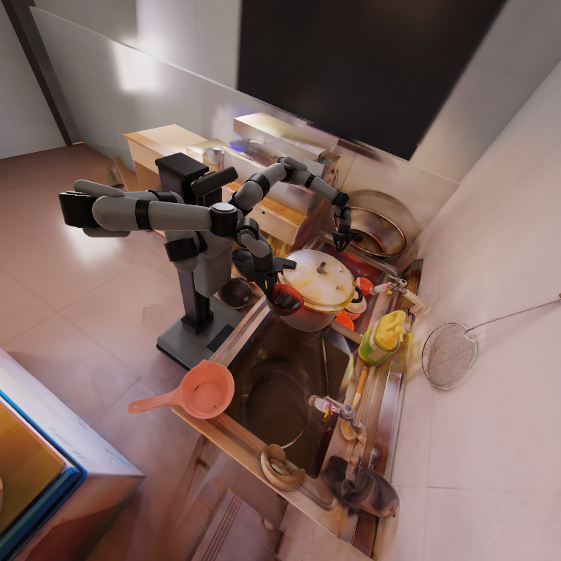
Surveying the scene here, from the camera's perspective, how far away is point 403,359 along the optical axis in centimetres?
83.0

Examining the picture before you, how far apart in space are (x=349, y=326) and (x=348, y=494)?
2.299ft

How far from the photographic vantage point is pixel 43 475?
1.687ft

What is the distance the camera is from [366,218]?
169.7 centimetres

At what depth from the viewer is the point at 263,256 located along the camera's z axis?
56.4cm

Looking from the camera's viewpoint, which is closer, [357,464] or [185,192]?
[357,464]

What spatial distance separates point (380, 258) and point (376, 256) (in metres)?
0.04

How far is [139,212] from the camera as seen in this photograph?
46.3cm

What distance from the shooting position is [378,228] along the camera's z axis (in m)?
1.69

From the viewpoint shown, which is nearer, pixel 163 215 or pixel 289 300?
pixel 163 215

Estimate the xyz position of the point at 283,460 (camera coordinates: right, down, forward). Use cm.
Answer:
(0.7, 51.8, 66.4)

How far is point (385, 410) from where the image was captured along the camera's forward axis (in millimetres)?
720

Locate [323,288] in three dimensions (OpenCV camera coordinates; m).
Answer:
(0.154, 0.028, 0.831)

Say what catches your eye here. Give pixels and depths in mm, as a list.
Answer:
- pink plastic water ladle [212, 378]: 761 mm
- tap [412, 296]: 939 mm
- sink basin [348, 348]: 1029 mm
- yellow detergent bottle [388, 322]: 860 mm
- dark cloth [380, 491]: 531 mm

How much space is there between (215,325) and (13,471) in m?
1.03

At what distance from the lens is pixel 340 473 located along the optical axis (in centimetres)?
64.9

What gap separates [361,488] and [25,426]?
0.82 metres
